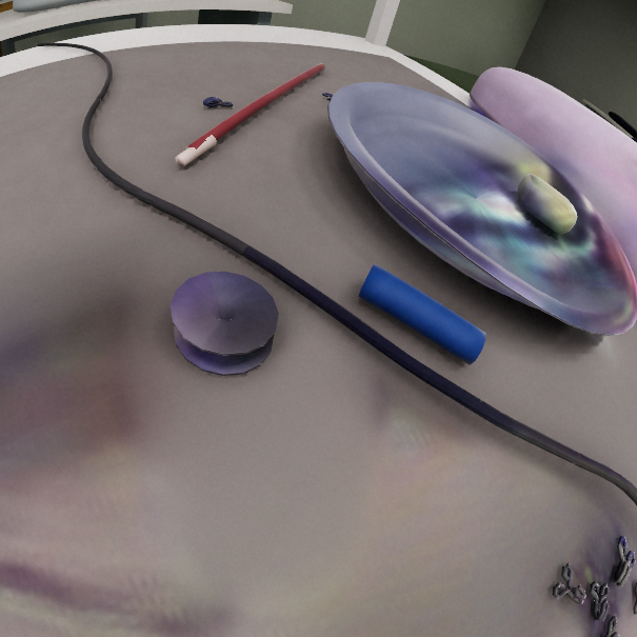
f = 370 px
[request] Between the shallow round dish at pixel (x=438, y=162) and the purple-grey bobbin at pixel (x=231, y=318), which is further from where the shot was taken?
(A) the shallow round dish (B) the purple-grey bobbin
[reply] A
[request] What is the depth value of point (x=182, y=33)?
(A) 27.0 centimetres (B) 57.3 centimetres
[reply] A
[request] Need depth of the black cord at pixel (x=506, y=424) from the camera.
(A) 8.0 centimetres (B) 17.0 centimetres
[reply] A
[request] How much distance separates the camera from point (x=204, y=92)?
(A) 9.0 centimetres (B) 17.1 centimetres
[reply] B
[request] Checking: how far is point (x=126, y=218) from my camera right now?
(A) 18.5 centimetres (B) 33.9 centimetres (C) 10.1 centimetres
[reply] C
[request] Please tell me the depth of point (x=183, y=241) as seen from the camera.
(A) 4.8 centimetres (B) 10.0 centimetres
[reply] B
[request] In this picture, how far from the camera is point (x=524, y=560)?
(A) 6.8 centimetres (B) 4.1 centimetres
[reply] A
